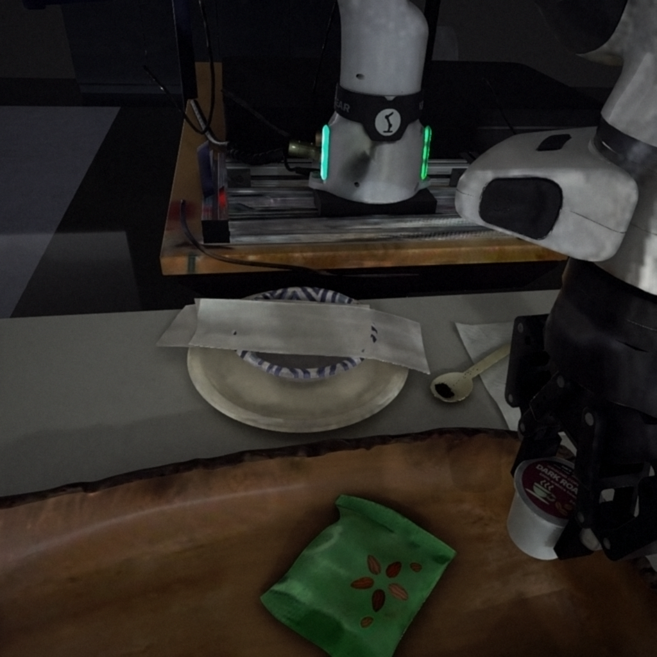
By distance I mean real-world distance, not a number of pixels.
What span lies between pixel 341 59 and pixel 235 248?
0.934 feet

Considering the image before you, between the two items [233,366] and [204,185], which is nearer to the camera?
[233,366]

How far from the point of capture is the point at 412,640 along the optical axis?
0.323 m

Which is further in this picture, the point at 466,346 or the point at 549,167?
the point at 466,346

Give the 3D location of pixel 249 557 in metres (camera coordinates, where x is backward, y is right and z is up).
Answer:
(-0.361, -0.053, -0.156)

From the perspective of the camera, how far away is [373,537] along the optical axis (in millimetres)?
356

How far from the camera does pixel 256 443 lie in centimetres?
46.5

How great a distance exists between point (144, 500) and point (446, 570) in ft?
0.697

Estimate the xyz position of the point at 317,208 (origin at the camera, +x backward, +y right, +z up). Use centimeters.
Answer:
(-77.1, -1.5, 17.4)

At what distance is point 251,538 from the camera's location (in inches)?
14.65

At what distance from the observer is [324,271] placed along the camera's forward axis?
2.521ft

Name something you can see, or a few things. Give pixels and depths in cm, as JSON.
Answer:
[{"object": "green packet", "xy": [377, 584], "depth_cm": 32.7}, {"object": "spoon", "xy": [453, 385], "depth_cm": 53.4}, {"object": "white folded napkin", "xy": [306, 321], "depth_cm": 54.0}]

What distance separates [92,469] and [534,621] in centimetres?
34.4

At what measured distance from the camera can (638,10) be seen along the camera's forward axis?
18.1cm

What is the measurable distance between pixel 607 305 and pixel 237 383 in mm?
377

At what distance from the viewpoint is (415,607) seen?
12.57 inches

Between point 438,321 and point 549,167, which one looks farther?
point 438,321

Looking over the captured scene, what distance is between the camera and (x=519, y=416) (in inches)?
19.72
